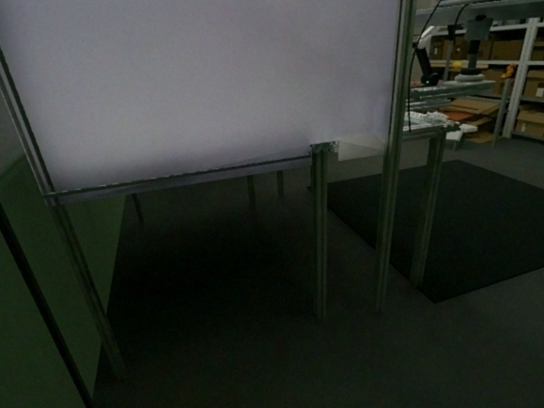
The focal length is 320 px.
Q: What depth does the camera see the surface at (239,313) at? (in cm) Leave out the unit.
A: 142
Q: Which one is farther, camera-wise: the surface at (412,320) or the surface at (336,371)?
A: surface at (412,320)
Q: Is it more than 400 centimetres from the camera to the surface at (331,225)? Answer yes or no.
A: no
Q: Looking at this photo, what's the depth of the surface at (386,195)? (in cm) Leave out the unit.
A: 112
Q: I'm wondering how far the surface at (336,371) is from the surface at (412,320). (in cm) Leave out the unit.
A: 41
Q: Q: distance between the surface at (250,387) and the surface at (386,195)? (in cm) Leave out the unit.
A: 81
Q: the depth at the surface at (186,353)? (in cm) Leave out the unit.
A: 125
